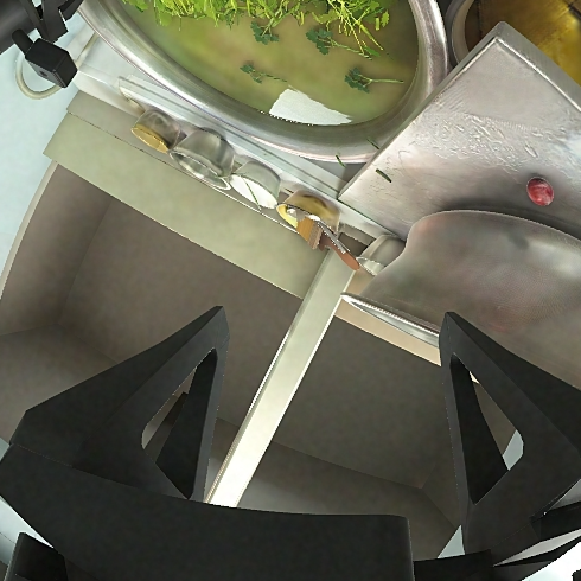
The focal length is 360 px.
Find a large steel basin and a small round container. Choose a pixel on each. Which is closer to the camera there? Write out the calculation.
Large steel basin: pixel (302, 104), depth: about 60.0 cm
Small round container: pixel (312, 199), depth: about 81.1 cm
Comparison: 60.0 < 81.1
Answer: large steel basin
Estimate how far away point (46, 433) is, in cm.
4.1
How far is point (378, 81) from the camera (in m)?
0.437
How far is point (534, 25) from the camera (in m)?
0.285
